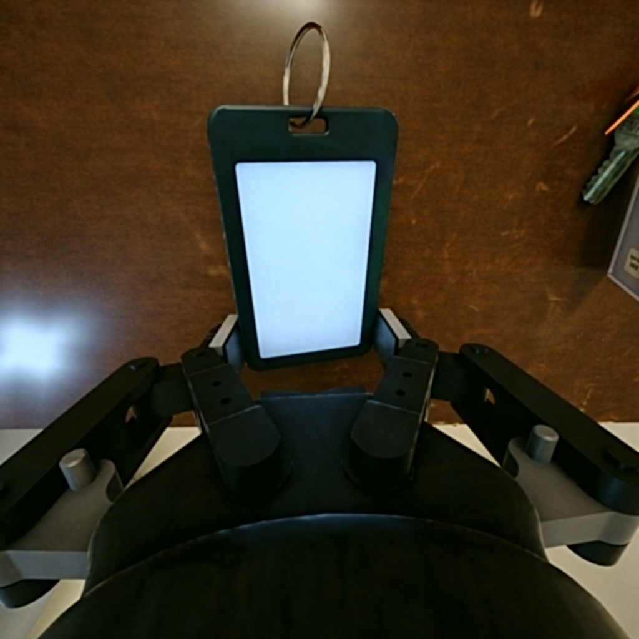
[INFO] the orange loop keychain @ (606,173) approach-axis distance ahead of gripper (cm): 3.2
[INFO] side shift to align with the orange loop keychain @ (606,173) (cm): 16.2 right
